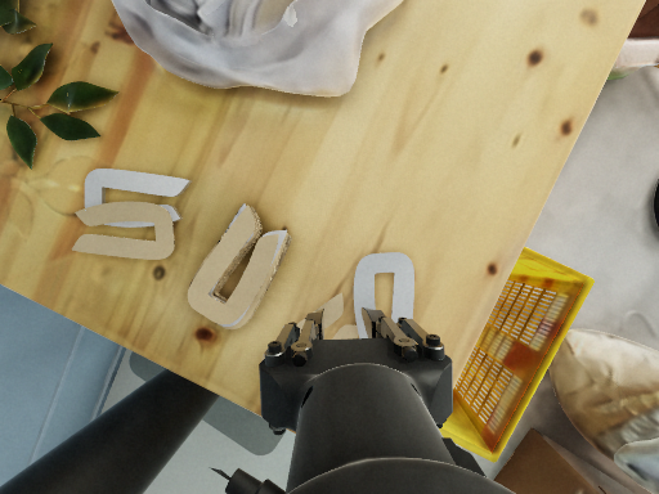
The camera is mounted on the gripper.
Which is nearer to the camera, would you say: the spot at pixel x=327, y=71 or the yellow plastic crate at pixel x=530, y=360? spot at pixel x=327, y=71
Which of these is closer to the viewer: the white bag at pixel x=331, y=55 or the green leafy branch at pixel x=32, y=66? white bag
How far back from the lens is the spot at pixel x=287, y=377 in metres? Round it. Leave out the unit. 0.10
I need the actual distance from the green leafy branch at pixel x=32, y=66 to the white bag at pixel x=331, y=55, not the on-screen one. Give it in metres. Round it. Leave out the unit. 0.35
